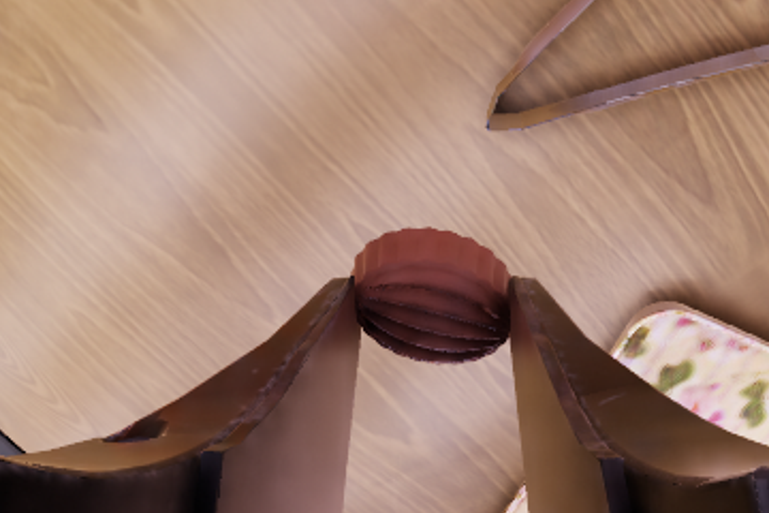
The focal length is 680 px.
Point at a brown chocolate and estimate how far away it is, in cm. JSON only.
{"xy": [411, 270], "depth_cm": 13.6}
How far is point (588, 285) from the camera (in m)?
0.34
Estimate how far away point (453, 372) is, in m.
0.37
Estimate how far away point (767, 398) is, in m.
0.36
